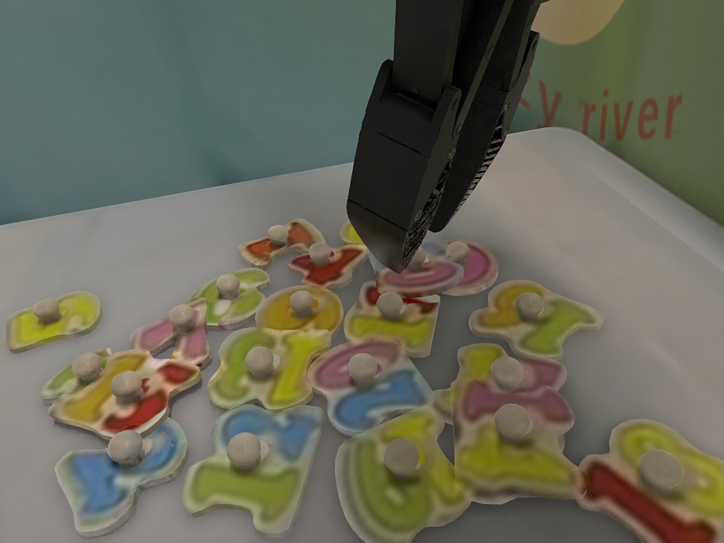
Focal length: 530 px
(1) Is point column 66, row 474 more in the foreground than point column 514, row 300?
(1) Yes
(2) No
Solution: (1)
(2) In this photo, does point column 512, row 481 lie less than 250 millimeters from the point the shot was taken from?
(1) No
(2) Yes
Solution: (2)
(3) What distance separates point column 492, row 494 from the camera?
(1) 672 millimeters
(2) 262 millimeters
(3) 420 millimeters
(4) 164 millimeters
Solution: (4)
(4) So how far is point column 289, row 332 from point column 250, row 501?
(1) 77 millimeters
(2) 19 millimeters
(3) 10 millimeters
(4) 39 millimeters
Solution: (1)
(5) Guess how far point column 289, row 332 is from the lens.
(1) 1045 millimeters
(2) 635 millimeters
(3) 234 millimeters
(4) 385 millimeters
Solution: (3)
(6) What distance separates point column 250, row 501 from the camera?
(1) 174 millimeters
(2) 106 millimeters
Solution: (1)
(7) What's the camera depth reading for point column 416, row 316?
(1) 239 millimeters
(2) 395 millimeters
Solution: (1)
